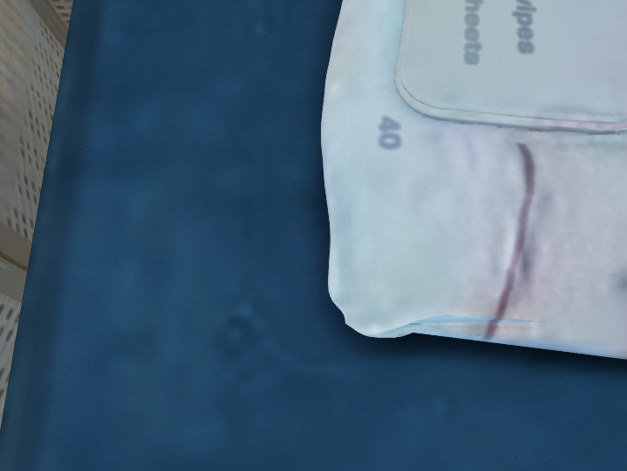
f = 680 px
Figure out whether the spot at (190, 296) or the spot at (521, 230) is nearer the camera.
spot at (521, 230)
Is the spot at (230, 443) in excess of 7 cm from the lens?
Yep.
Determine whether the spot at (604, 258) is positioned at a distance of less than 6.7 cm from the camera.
Nope.
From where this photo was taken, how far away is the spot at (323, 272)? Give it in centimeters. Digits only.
17.5
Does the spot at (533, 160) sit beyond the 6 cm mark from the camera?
Yep.
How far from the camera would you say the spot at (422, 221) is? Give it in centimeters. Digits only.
14.6
